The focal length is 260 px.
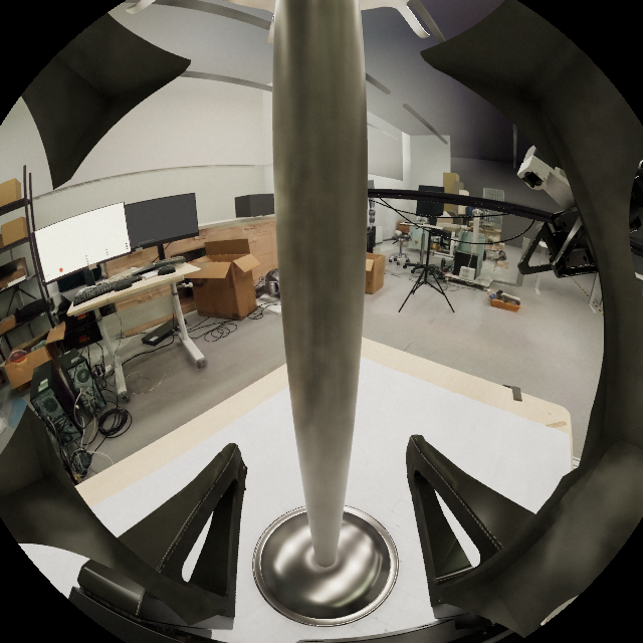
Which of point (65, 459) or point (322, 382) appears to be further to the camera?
point (65, 459)

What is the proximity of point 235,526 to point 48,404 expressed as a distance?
5.041 feet

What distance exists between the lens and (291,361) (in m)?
0.059

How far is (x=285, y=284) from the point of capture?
2.01 inches

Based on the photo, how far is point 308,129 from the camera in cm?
3.5

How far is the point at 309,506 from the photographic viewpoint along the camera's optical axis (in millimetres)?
95

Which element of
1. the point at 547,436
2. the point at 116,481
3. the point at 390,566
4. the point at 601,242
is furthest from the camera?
the point at 547,436

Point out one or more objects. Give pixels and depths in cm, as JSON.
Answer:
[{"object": "utensil stand", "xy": [320, 543], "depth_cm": 12.0}]

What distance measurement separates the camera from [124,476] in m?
0.263

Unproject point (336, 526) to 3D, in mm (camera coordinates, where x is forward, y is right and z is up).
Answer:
(107, 8, -109)

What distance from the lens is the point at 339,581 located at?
0.500ft

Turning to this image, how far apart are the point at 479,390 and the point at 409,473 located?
1.486ft

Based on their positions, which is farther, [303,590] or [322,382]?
[303,590]

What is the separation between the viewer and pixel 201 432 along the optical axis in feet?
1.210

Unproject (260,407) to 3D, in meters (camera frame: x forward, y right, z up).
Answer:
(0.402, -0.100, -0.141)

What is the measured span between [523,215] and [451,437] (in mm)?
811

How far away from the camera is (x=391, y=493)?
25.6 centimetres

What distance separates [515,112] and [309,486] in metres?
0.107
